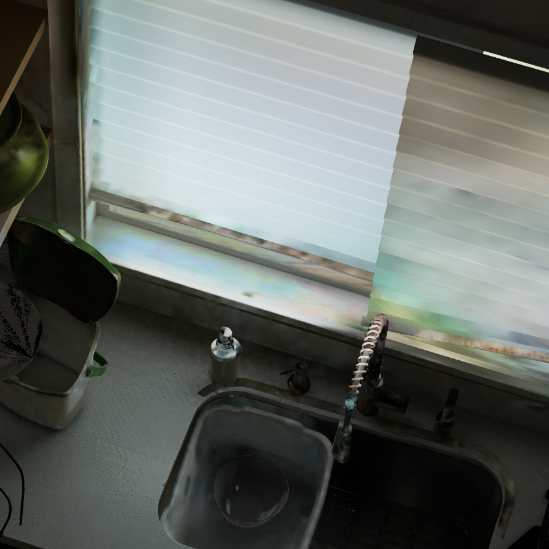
Q: Estimate the camera's range to point (88, 522). No need to be exact.
A: Point (88, 522) lies at roughly 4.3 m from the camera.
Q: Estimate the camera's range to the soap dispenser seen at (222, 364). No need to be exact.
A: The soap dispenser seen at (222, 364) lies at roughly 4.4 m from the camera.
Q: Estimate the camera's range to the wire grid seen at (468, 545). No need to be exact.
A: The wire grid seen at (468, 545) lies at roughly 4.6 m from the camera.
Q: Estimate the camera's range to point (239, 396). No need to be exact.
A: Point (239, 396) lies at roughly 4.5 m from the camera.
